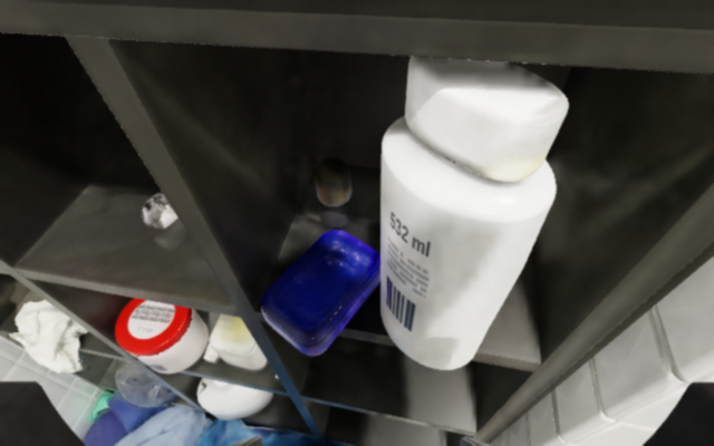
Prompt: Quick one: depth of the blue container near [305, 309]? No need to be exact.
Response: Around 29 centimeters.

Prompt: Quick one: depth of the spot at pixel [445, 192]? No need to be exact.
Response: Around 16 centimeters.

Prompt: Quick one: depth of the spot at pixel [172, 104]? No need to be exact.
Response: Around 19 centimeters.

Prompt: Quick one: depth of the spot at pixel [286, 217]? No need to be exact.
Response: Around 37 centimeters.

